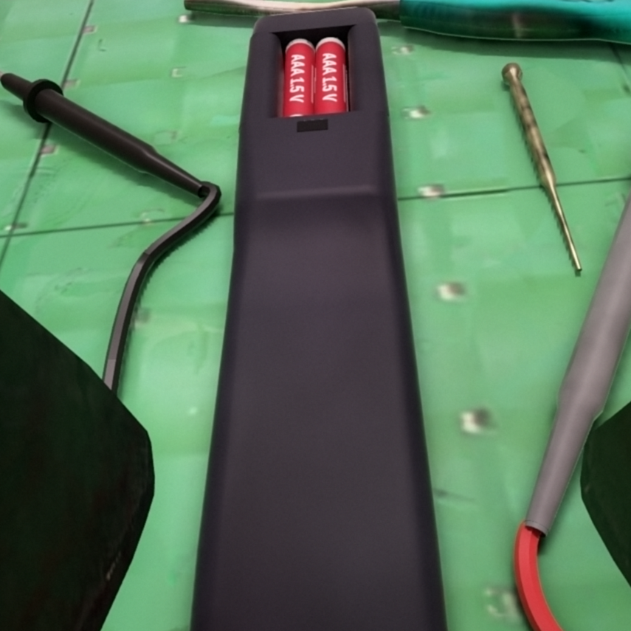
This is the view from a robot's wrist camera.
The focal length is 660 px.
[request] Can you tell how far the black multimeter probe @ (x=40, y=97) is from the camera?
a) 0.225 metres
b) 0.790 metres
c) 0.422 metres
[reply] a
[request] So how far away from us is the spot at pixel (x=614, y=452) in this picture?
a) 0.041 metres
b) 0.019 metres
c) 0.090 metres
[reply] c
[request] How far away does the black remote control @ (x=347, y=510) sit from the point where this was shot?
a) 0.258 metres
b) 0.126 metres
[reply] b
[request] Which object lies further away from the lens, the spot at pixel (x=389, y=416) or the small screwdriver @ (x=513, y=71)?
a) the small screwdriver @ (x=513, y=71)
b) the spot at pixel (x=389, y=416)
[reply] a
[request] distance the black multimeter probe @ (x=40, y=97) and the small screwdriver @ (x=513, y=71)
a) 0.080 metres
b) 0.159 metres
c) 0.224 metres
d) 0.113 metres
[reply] b
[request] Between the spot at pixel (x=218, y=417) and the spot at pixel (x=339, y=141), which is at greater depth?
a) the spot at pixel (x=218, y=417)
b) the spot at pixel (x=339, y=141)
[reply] b
